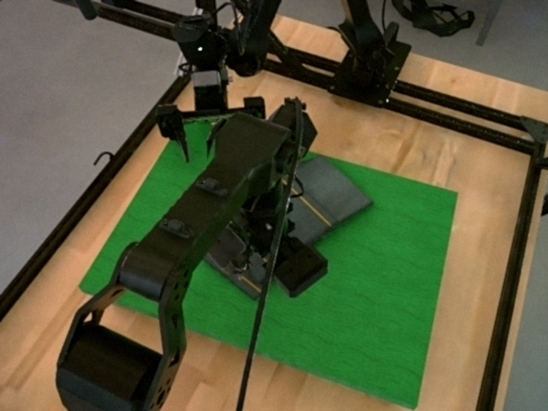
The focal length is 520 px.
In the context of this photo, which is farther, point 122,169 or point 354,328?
point 122,169

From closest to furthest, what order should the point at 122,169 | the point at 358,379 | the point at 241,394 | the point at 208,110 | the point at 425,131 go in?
the point at 241,394 → the point at 358,379 → the point at 208,110 → the point at 122,169 → the point at 425,131

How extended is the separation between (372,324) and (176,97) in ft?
2.10

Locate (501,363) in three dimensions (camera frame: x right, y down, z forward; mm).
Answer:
(337, 235, 778)

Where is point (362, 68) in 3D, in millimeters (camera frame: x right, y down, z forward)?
(177, -275, 1048)

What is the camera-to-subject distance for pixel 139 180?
0.98 m

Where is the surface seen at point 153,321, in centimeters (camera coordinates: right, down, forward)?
(-19.0, 18.3, 82.8)

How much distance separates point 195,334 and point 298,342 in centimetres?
18.7

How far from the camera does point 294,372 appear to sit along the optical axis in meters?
0.79

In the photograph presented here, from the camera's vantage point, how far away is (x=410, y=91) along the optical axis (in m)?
1.11

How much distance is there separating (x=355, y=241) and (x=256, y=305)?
0.606 feet

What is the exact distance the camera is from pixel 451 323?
83.3 centimetres

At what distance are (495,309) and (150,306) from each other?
0.54 metres

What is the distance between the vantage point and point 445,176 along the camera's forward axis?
1.00 m

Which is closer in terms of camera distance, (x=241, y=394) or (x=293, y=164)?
(x=241, y=394)

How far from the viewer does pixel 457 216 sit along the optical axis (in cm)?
94.8

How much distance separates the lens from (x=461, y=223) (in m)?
0.94

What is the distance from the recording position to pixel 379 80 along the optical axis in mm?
1067

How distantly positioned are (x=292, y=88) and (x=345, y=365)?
0.64m

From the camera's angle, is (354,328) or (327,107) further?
(327,107)

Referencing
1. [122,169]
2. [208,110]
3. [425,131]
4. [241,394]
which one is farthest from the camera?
[425,131]

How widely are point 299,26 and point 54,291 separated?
31.84 inches

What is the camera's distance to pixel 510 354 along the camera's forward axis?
80.6 cm
